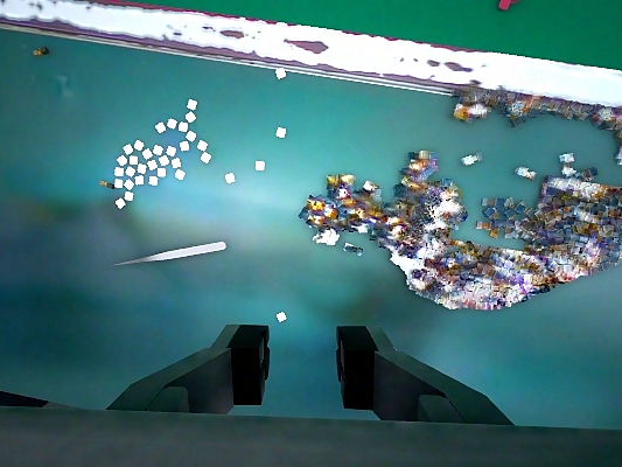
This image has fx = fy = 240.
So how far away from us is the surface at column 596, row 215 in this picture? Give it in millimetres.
281
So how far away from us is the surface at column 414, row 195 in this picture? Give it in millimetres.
269
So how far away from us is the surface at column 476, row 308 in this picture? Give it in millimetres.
281
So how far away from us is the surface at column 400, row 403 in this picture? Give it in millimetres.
61
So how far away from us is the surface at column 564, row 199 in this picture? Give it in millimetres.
278
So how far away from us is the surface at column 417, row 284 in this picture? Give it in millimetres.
278
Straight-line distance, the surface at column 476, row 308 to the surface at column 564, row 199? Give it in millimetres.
146
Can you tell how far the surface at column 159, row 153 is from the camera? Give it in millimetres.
257
